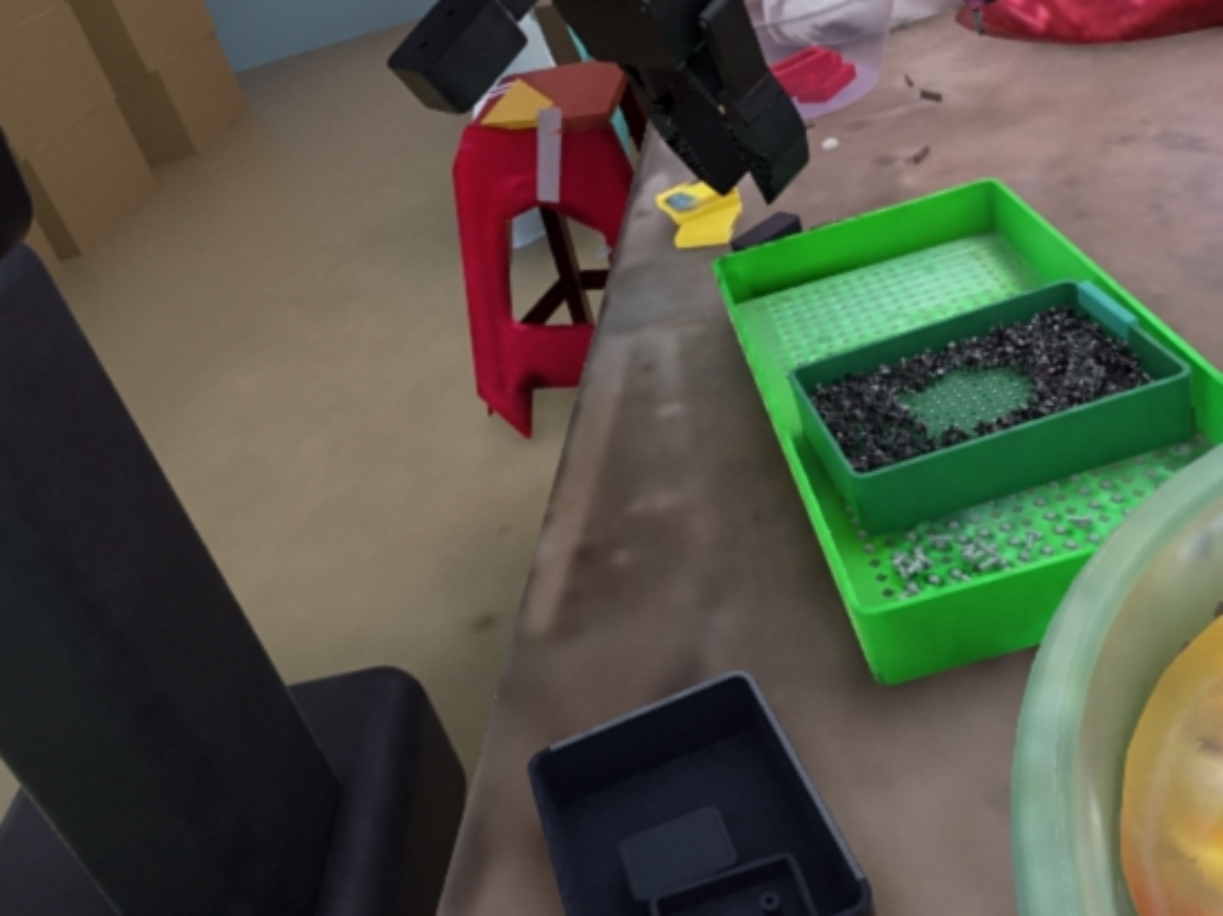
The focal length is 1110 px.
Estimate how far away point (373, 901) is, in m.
0.918
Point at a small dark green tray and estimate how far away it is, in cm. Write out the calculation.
Location: (1148, 415)
Edges: (819, 455), (1164, 347)
Apparent size = √((1164 − 819)² + (455 − 347)²) = 362 px
True size ≈ 12.4 cm
Distance from the camera = focal length × true size / apparent size = 1110 × 12.4 / 362 = 38.0 cm
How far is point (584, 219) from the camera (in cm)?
162.0
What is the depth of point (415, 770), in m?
1.055
